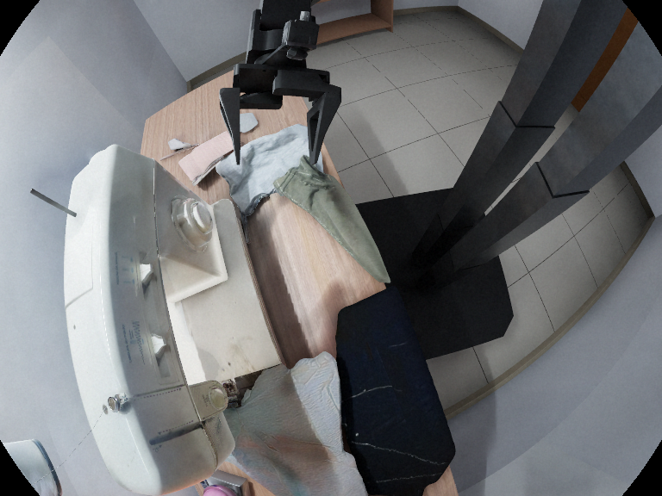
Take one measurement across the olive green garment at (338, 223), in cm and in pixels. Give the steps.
True size ≈ 6.1 cm
Opposite edges: (330, 234), (355, 206)
Size in pixels = √((355 - 330)² + (234 - 206)²) = 38 px
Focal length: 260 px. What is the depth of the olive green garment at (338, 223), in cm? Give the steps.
Depth = focal length × true size / size in pixels = 260 × 6.1 / 38 = 41.7 cm
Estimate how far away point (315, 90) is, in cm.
23.5
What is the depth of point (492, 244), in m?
0.352
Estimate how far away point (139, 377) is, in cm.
14.6
